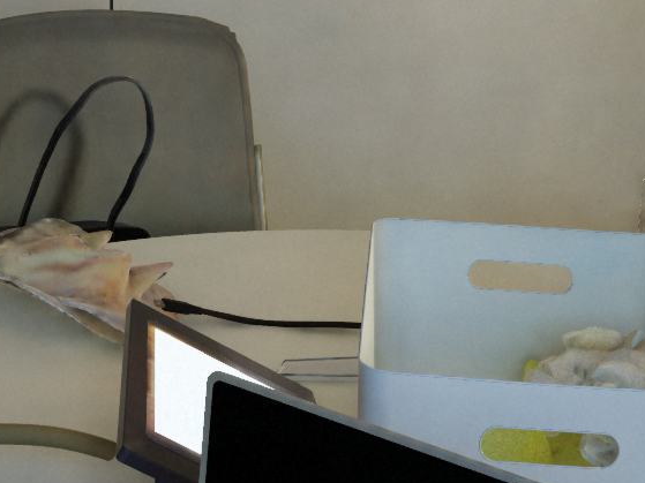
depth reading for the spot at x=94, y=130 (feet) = 7
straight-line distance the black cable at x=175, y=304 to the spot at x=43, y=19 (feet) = 2
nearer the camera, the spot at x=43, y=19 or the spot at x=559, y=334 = spot at x=559, y=334
